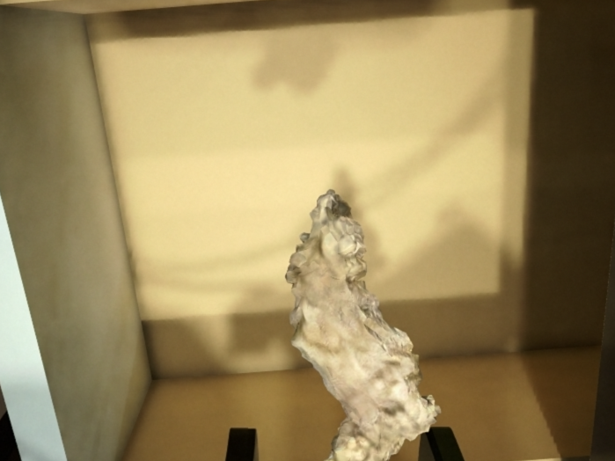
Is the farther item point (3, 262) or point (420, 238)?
point (420, 238)

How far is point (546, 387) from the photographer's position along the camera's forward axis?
34.6 cm

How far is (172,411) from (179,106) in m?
0.176

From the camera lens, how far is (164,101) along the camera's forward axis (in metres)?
0.327

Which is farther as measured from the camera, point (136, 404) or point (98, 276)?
point (136, 404)

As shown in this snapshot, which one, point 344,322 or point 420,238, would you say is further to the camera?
point 420,238

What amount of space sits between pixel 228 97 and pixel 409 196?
0.389 ft

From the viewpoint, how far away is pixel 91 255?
0.293 meters

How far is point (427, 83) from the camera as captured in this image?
33.0cm

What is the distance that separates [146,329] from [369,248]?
0.486 ft

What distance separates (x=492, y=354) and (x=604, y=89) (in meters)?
0.173

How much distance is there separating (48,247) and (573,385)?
29.2 cm

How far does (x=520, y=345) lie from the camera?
0.384 metres

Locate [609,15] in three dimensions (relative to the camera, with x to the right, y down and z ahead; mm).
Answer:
(162, -115, 322)

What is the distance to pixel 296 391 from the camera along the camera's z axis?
0.360m

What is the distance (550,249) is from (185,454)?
0.243 m

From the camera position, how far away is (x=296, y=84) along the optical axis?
0.327 meters

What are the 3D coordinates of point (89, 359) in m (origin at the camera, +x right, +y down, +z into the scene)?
(-0.103, 0.061, 0.278)

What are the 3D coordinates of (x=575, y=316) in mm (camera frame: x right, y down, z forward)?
(170, 54, 379)

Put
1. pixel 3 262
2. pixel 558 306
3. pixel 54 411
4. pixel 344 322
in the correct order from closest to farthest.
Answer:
pixel 344 322 → pixel 3 262 → pixel 54 411 → pixel 558 306

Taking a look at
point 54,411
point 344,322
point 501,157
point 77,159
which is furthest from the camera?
point 501,157

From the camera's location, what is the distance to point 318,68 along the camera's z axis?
0.325 metres

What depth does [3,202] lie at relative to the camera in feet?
0.686
